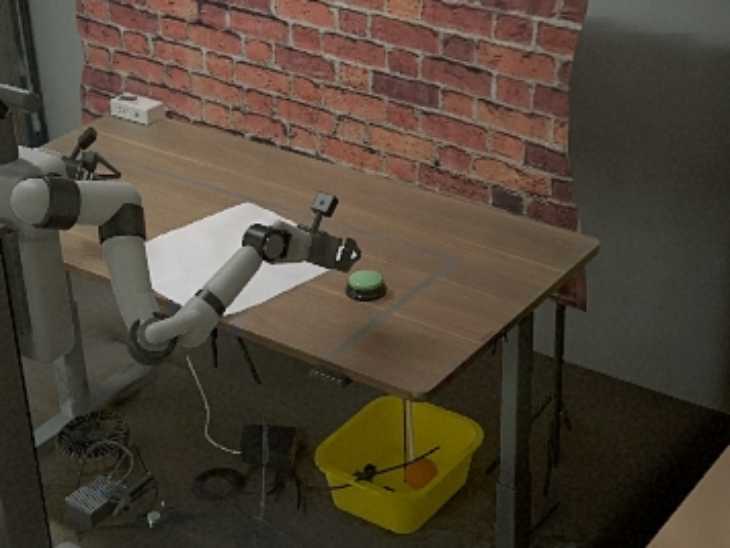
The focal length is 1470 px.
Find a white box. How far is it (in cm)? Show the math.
Pixel: (154, 109)
Endpoints: (111, 102), (165, 116)
Apparent size = sqrt((165 - 111)^2 + (116 - 102)^2) = 56 px
Real size ≈ 15.6 cm
Distance from the camera = focal length * real size / apparent size = 1470 * 15.6 / 56 = 409.5 cm
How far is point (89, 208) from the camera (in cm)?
264.7
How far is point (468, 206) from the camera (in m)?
3.454
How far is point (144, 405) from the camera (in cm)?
433.6
